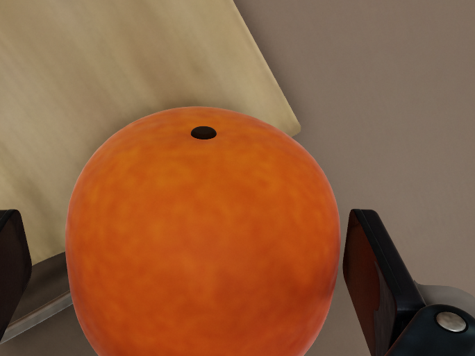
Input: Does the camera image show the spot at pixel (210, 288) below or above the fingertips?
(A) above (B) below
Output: B
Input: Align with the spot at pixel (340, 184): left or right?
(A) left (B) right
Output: B
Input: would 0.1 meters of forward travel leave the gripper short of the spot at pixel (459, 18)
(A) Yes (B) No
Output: B
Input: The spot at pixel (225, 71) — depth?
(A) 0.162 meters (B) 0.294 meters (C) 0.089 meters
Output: A
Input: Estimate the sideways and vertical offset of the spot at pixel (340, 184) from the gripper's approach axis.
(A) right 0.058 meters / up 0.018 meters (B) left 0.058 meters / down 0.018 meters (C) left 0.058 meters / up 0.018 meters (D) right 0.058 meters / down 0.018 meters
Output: D
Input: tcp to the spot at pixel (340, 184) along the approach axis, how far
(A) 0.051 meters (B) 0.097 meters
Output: A
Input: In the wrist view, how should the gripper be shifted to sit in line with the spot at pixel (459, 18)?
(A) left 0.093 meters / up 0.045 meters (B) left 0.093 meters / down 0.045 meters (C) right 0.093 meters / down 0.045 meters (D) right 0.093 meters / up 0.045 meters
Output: D
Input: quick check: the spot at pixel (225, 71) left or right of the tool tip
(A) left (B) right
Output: B
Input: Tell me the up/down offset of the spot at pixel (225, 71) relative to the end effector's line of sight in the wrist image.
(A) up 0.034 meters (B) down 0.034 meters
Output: A
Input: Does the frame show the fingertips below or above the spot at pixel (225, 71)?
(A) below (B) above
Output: A
